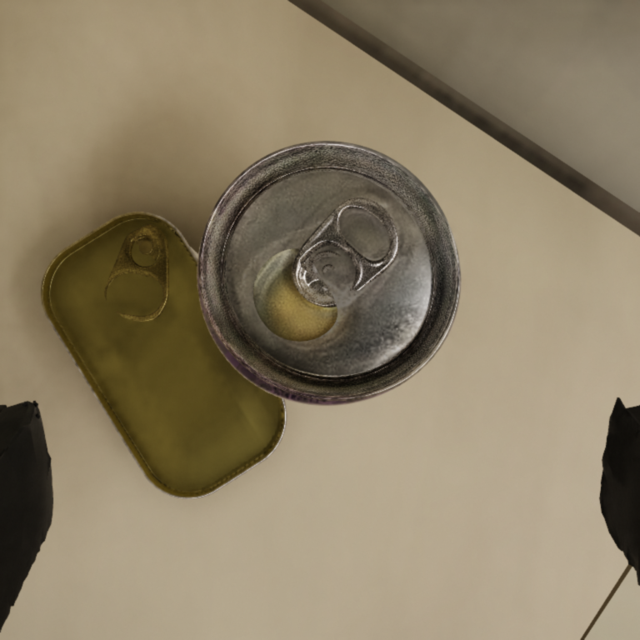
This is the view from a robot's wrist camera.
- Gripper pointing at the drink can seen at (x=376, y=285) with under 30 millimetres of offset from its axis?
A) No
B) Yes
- B
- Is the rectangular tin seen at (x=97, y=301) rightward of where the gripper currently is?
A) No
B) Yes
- A
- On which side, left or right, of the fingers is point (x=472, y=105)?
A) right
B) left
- A
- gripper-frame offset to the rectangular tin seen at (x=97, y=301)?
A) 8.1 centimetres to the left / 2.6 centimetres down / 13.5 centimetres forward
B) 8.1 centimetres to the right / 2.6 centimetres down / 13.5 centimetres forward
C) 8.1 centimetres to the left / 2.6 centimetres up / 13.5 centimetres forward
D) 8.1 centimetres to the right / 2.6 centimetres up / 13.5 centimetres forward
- A
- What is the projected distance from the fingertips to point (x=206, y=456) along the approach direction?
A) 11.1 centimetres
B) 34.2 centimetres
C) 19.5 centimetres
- A
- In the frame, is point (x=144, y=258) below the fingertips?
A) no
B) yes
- A
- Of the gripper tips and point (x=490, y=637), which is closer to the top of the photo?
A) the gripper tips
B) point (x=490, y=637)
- A
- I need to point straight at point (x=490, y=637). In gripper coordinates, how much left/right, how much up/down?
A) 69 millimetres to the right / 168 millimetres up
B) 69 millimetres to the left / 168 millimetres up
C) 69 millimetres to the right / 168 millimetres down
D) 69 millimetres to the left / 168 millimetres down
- C
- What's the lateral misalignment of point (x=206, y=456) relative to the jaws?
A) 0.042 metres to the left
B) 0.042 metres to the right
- A
